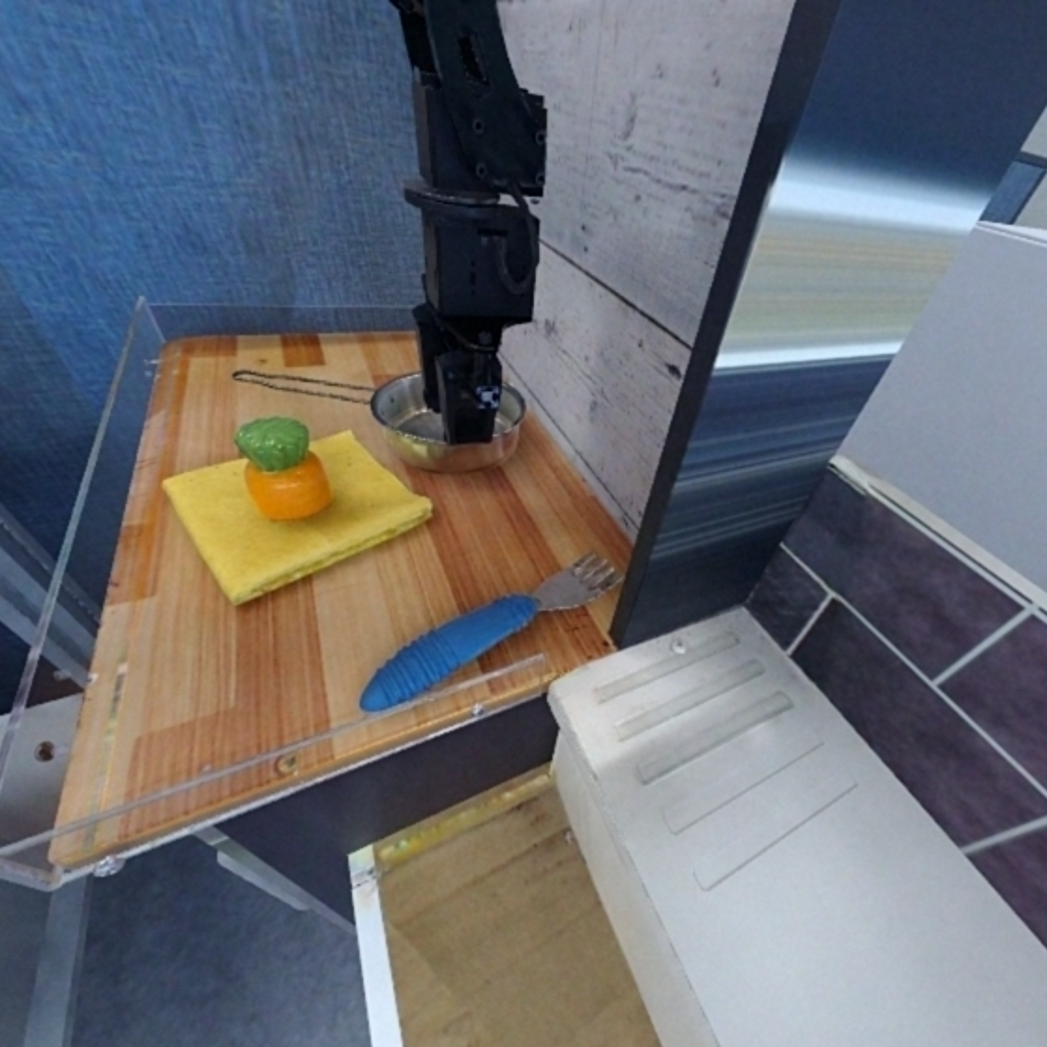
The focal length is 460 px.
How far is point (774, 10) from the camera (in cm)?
13.7
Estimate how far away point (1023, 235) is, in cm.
52.0
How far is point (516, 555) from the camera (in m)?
0.261
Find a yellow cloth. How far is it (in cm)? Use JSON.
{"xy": [291, 553], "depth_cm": 22.8}
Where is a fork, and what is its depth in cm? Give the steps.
Pixel: (502, 619)
Opposite edges: (359, 699), (604, 563)
Size in the image = √((604 − 359)² + (699 − 563)²) = 280 px
Real size ≈ 13.6 cm
Depth = focal length × real size / size in the image = 460 × 13.6 / 280 = 22.3 cm
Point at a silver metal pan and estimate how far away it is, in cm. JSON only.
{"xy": [422, 431], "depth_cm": 33.4}
